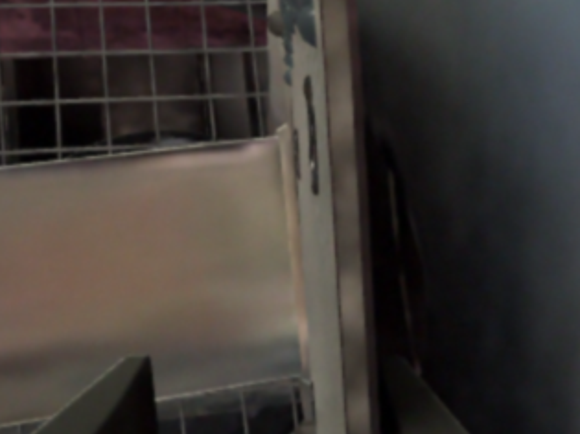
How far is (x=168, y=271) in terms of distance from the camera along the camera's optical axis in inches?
12.23

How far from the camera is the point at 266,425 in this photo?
136.2cm

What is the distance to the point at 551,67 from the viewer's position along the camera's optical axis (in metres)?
0.12

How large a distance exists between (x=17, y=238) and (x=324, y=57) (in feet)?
0.80

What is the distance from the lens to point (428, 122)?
0.501ft

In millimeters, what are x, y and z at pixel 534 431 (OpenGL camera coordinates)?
(34, -30, -126)

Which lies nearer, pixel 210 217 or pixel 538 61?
pixel 538 61

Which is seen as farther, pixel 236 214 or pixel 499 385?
pixel 236 214

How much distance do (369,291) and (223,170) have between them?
0.24 metres

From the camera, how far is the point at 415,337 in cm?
44.6

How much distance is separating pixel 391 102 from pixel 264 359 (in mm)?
156

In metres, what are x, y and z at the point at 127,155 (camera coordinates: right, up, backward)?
(-0.055, 0.021, -0.314)

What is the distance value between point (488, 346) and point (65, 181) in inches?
8.11

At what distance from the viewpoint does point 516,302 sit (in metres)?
0.13

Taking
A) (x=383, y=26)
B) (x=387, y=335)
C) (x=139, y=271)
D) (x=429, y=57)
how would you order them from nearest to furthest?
(x=429, y=57)
(x=383, y=26)
(x=139, y=271)
(x=387, y=335)

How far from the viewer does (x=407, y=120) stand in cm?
16.5

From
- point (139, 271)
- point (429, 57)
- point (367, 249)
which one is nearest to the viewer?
point (367, 249)

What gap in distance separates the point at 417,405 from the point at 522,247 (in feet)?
0.12

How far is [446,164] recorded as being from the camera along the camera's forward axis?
0.475 feet

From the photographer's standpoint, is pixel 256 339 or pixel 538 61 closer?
pixel 538 61

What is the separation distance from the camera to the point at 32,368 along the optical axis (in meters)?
0.30

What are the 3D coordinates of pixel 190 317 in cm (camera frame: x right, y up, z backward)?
(-3.3, -3.4, -31.0)

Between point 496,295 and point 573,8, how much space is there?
1.65 inches
